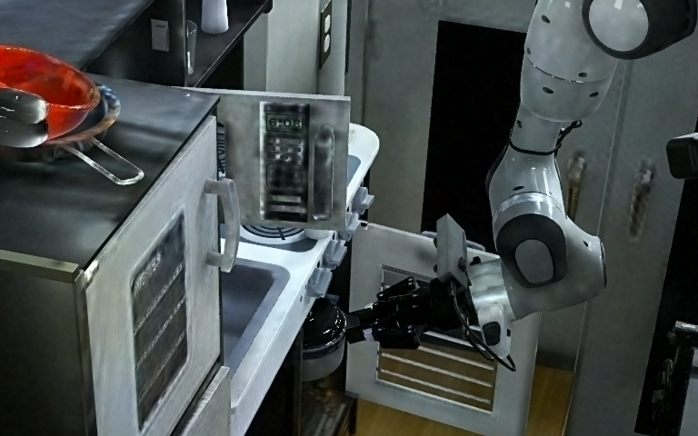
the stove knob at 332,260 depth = 1.82 m.
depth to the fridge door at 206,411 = 1.38 m.
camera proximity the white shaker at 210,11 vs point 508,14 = The white shaker at 210,11.
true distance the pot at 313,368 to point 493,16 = 0.69 m.
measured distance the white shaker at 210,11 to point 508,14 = 0.62 m.
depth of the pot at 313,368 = 1.85 m.
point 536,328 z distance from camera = 1.97 m.
